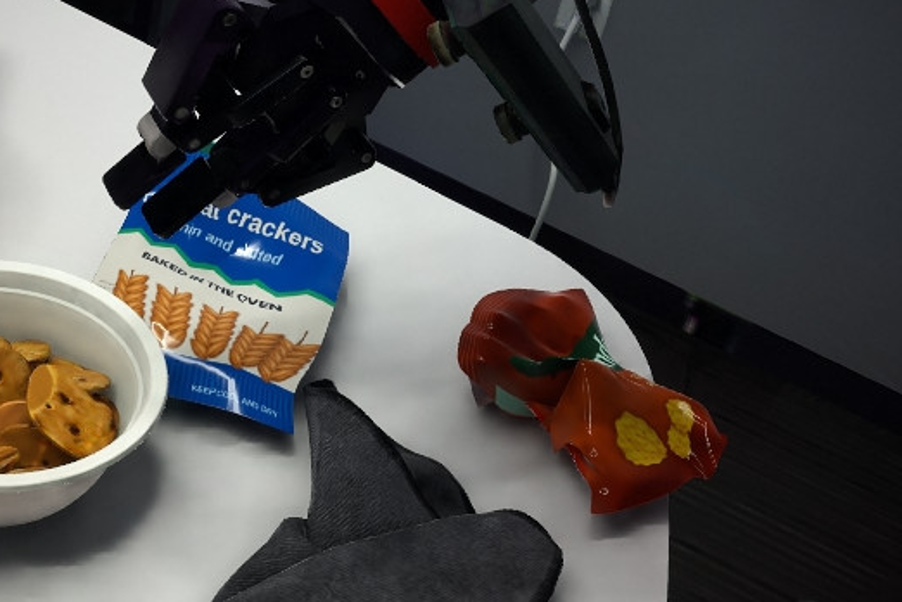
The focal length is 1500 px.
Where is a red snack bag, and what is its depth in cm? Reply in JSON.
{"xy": [543, 352], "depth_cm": 81.7}
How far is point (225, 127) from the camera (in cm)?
64.3
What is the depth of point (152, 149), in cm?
64.1
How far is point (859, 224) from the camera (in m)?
2.00
